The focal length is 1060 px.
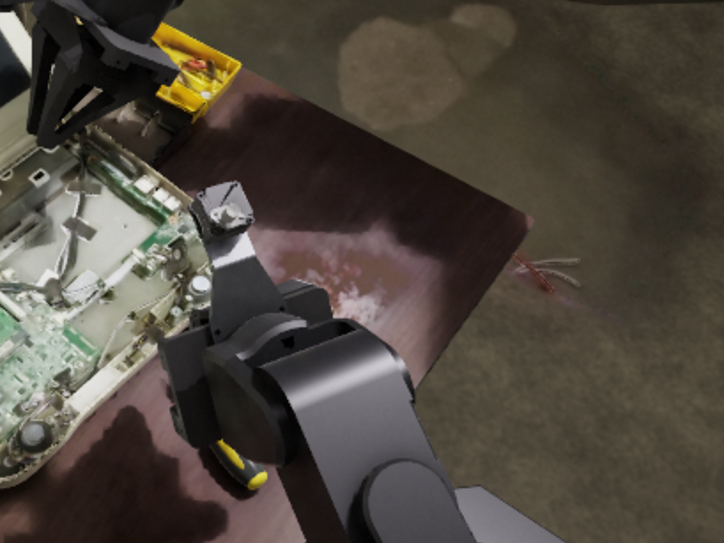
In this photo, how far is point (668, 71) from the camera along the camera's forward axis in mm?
2161

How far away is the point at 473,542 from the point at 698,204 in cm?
159.0

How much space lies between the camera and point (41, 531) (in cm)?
65.6

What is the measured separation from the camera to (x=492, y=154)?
1944mm

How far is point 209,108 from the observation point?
0.892 meters

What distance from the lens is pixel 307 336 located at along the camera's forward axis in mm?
550

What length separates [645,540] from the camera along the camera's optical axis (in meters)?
1.575

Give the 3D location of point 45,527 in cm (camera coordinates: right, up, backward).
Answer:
(-20.2, -16.5, -65.7)

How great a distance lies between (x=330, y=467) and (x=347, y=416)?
0.026m

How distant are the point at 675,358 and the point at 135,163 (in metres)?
1.176

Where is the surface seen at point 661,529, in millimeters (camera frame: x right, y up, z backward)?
(407, -361, -1591)

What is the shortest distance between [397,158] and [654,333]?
1000 millimetres

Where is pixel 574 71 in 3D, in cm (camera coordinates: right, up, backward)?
(38.9, 37.8, -211.1)

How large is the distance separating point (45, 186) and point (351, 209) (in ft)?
0.799

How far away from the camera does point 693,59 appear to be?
2.195m

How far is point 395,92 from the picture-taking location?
6.516 feet

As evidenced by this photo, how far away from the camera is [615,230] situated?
1898 millimetres
